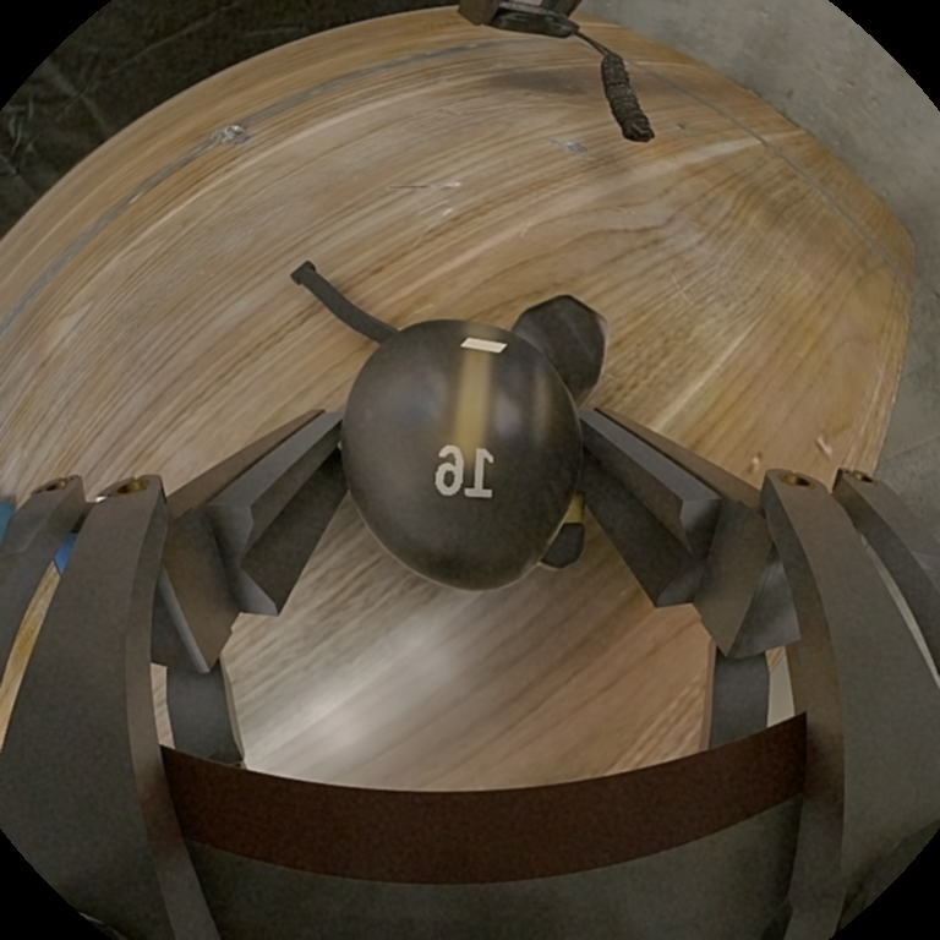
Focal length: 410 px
The arm's lateral step to align the jaws with the black braided strap near column 624, row 97 is 0.077 m to the right.
Lining the jaws up with the black stopwatch near column 514, row 16 requires a translation of 0.035 m to the right and 0.248 m up.
The fingertips would draw level with the black braided strap near column 624, row 97 after a forward move of 0.057 m.
